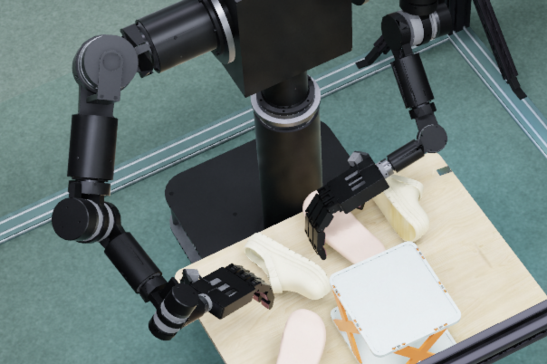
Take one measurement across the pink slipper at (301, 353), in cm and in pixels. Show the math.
Physical size ≈ 10.3 cm
Opposite edges: (279, 348), (320, 359)
Size in the image = √((320 - 279)² + (359 - 348)²) = 42 px
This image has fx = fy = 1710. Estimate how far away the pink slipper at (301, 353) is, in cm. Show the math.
Depth = focal length × physical size / size in the image = 1710 × 10.3 / 42 = 419.4 cm
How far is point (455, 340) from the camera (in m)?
4.288
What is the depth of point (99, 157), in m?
3.900
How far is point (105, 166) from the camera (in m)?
3.910
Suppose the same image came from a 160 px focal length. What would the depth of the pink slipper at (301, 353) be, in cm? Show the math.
Depth = focal length × physical size / size in the image = 160 × 10.3 / 42 = 39.2 cm
